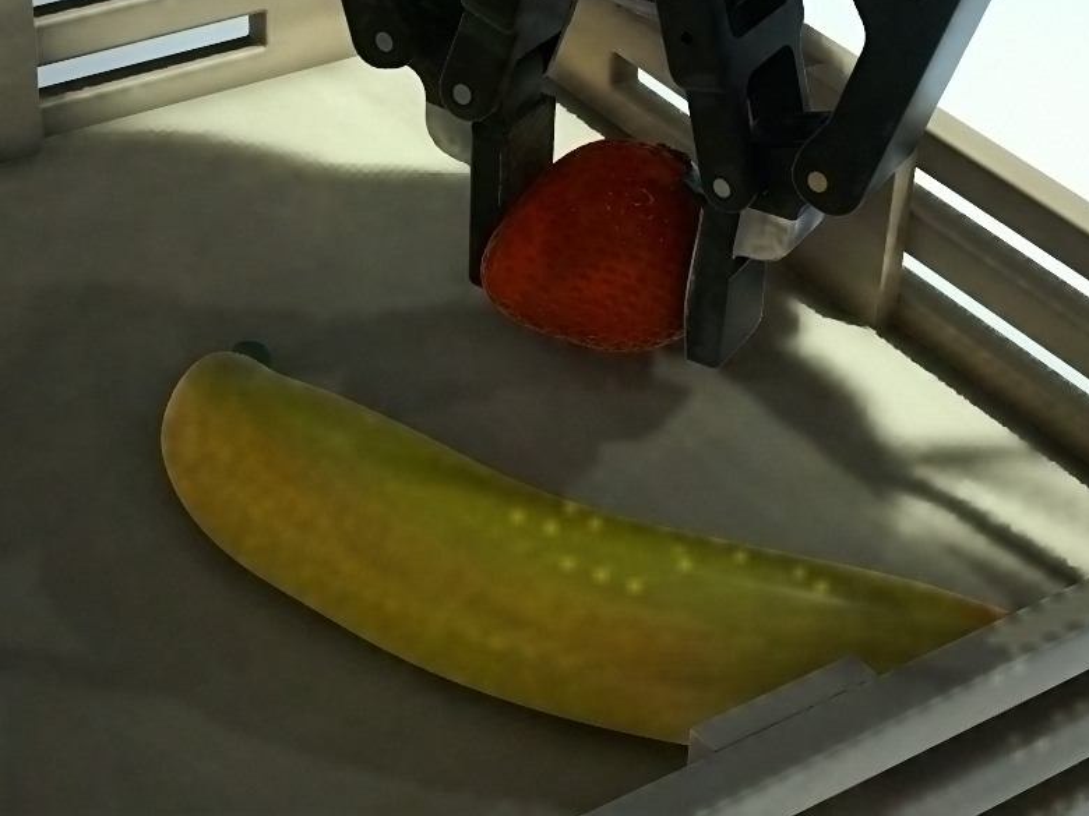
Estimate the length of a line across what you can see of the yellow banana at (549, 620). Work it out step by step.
Physical size ≈ 3.5 cm
Edges: (519, 704), (590, 508)
Size in pixels = √((590 - 519)² + (704 - 508)²) = 208 px
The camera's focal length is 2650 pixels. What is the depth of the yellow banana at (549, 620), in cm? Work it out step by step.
Distance = focal length × physical size / size in pixels = 2650 × 3.5 / 208 = 44.6 cm
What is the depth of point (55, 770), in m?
0.427
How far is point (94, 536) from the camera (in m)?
0.479
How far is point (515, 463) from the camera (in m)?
0.507
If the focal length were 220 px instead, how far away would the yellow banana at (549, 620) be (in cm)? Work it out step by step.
Distance = focal length × physical size / size in pixels = 220 × 3.5 / 208 = 3.7 cm
